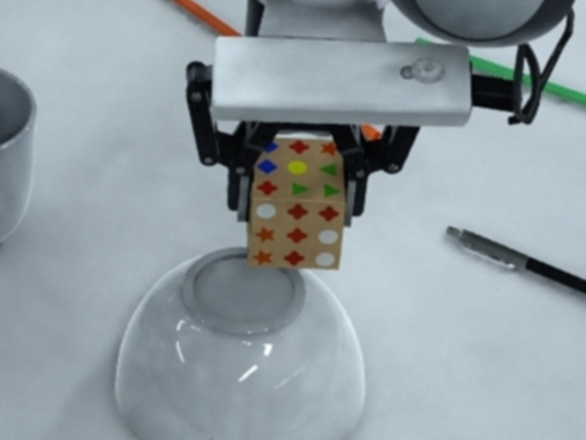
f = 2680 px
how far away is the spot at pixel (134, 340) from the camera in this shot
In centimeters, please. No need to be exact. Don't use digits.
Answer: one hundred fifty-nine centimetres
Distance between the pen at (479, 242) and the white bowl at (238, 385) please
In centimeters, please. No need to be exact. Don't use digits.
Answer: twenty-five centimetres
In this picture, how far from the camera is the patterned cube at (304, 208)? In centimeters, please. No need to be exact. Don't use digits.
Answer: one hundred fifty-two centimetres
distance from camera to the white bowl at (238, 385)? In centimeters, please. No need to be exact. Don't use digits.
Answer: one hundred fifty-five centimetres
